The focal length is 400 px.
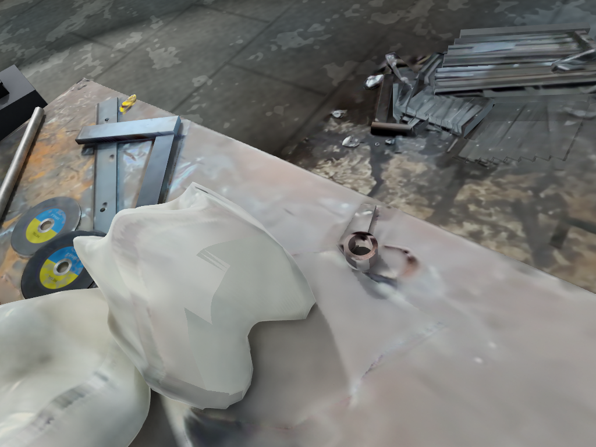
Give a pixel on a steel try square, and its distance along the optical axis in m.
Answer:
[167, 134], 0.609 m

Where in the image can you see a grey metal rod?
(29, 132)

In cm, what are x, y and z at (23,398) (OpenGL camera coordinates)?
(-21.2, -13.5, -30.9)

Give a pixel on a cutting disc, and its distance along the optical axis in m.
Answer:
(60,209), 0.564 m

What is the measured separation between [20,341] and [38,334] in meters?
0.01

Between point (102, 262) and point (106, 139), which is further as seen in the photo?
point (106, 139)

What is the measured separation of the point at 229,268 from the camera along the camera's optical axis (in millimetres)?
350

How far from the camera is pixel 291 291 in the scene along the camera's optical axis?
0.38 meters

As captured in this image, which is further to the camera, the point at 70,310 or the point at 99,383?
the point at 70,310

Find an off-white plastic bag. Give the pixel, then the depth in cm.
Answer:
(199,254), 34.1 cm

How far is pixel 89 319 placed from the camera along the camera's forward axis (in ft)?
1.31

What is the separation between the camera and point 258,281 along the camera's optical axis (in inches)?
14.32

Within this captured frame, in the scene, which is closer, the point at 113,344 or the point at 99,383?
the point at 99,383

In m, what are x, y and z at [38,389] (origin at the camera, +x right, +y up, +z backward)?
(-0.207, -0.132, -0.319)

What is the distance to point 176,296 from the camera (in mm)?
334

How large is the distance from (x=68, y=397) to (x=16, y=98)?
26.71 inches

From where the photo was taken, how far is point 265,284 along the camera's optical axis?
36.8 centimetres

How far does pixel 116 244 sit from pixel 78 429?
14.4 centimetres

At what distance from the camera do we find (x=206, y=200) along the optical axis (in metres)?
0.35

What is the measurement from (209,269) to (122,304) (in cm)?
7.5

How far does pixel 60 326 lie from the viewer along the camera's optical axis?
38.7cm

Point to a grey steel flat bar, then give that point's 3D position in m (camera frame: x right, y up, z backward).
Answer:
(105,173), at (-0.282, 0.073, -0.588)
